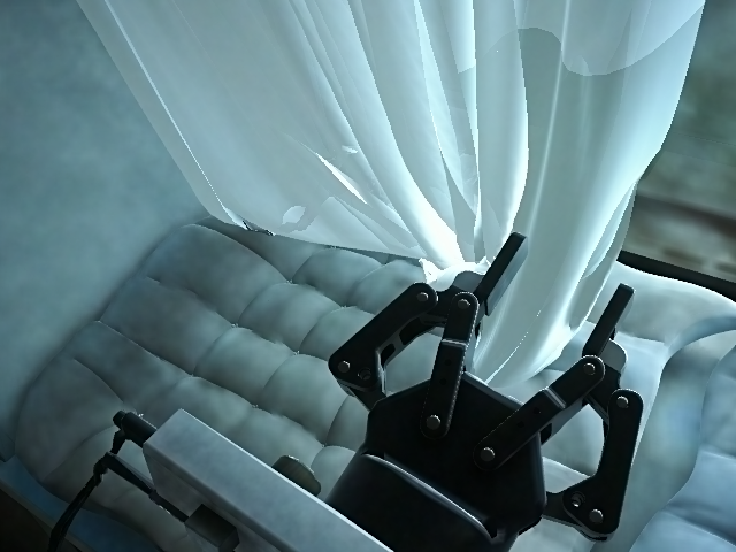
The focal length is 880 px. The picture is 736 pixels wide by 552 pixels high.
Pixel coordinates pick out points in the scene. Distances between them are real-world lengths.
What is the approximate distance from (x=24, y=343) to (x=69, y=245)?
9.4 centimetres

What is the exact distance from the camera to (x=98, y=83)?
75.7 centimetres

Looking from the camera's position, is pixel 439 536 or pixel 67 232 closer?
pixel 439 536

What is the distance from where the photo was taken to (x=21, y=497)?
0.770 metres

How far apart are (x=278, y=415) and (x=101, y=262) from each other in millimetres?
236

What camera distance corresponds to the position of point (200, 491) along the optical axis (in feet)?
0.946

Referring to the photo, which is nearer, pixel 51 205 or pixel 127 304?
pixel 51 205

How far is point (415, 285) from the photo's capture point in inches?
15.80

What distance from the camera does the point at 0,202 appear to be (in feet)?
2.351

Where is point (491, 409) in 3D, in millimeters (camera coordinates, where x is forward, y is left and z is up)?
(374, -52, -57)

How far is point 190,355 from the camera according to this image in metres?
0.781

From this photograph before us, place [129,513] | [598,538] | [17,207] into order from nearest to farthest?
1. [598,538]
2. [129,513]
3. [17,207]

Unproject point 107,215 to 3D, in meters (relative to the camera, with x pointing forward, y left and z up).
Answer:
(0.807, 0.238, 0.055)

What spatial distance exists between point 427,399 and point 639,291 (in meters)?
0.404

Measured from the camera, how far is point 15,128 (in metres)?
0.707

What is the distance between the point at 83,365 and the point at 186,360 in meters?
0.097

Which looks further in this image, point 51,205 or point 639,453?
point 51,205

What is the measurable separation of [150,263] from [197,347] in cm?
11.2

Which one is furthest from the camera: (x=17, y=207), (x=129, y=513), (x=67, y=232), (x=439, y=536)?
(x=67, y=232)

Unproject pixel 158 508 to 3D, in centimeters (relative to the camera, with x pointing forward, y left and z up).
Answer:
(66.7, 15.9, -17.6)

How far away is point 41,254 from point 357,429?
12.42 inches

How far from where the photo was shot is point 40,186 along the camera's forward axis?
2.435 feet

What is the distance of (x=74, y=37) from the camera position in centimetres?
72.5
